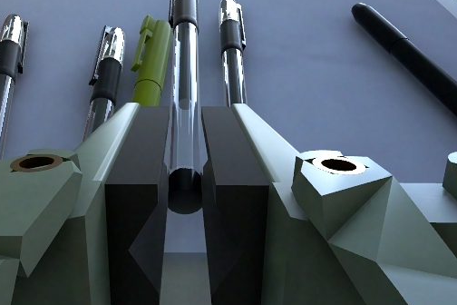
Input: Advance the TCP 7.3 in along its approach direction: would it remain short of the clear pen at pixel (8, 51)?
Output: No.
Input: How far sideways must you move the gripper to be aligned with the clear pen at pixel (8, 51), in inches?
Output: The sideways correction needed to align the end effector with the clear pen at pixel (8, 51) is 3.3 in to the left.
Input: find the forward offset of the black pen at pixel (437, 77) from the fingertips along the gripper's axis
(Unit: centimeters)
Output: For the fingertips to be even with the black pen at pixel (437, 77), the arm must advance 7.5 cm.
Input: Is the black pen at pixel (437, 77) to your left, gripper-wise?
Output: No.
